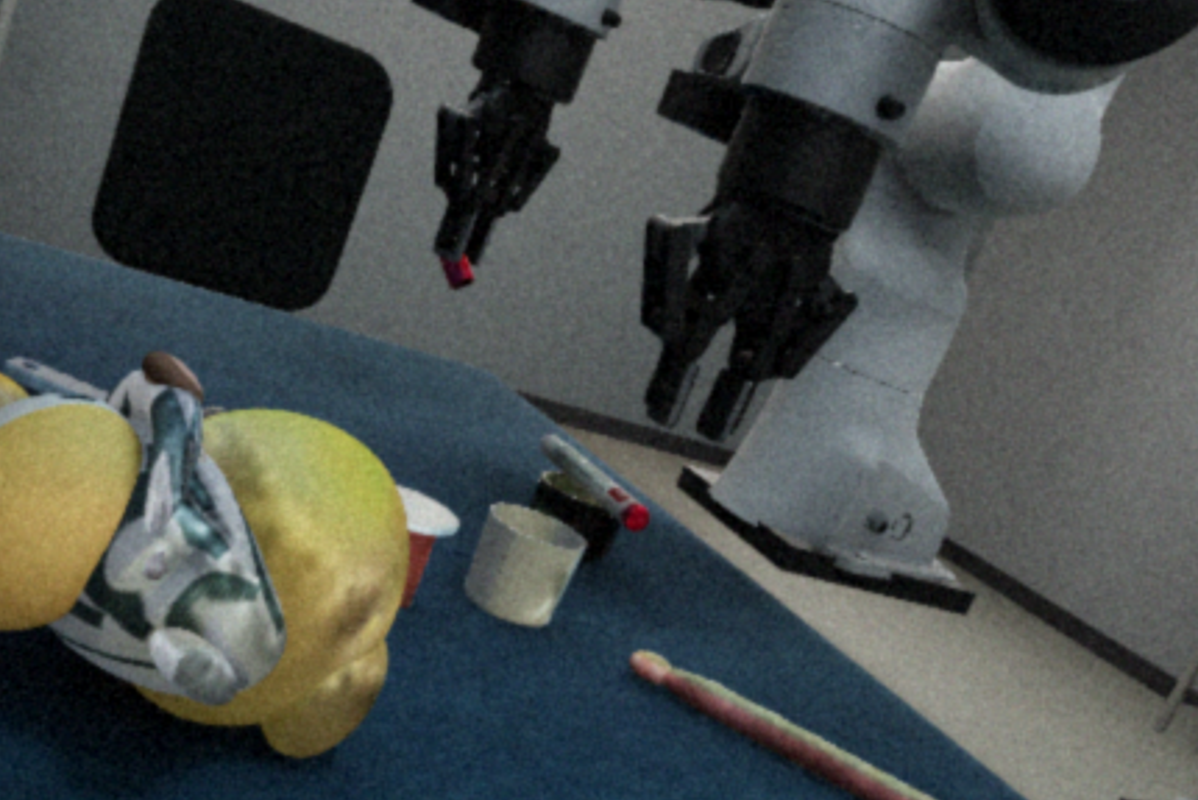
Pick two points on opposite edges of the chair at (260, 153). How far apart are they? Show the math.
Physical size ≈ 42.4 cm
Endpoints: (120, 113), (364, 184)
Size in the image = √((364 − 120)² + (184 − 113)²) = 254 px
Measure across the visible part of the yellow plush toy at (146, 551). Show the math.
Physical size ≈ 8.5 cm
Endpoints: (98, 665), (204, 418)
Size in the image = √((204 − 98)² + (665 − 418)²) = 269 px
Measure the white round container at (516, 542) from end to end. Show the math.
Physical size ≈ 5.0 cm
Endpoints: (476, 550), (567, 581)
Size in the image = √((567 − 476)² + (581 − 550)²) = 96 px
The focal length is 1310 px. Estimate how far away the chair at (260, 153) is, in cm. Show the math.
Distance = focal length × physical size ÷ size in the image = 1310 × 42.4 ÷ 254 = 218.7 cm
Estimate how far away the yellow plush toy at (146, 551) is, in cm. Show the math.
Distance = focal length × physical size ÷ size in the image = 1310 × 8.5 ÷ 269 = 41.4 cm
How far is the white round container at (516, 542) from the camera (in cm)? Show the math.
Distance = focal length × physical size ÷ size in the image = 1310 × 5.0 ÷ 96 = 68.2 cm
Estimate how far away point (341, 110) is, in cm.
224.0
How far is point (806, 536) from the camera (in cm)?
102.7
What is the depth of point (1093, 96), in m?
0.92
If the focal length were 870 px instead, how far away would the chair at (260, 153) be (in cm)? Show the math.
Distance = focal length × physical size ÷ size in the image = 870 × 42.4 ÷ 254 = 145.2 cm
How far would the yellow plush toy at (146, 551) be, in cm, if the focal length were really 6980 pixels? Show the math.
Distance = focal length × physical size ÷ size in the image = 6980 × 8.5 ÷ 269 = 220.6 cm
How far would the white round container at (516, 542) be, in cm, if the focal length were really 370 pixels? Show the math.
Distance = focal length × physical size ÷ size in the image = 370 × 5.0 ÷ 96 = 19.3 cm
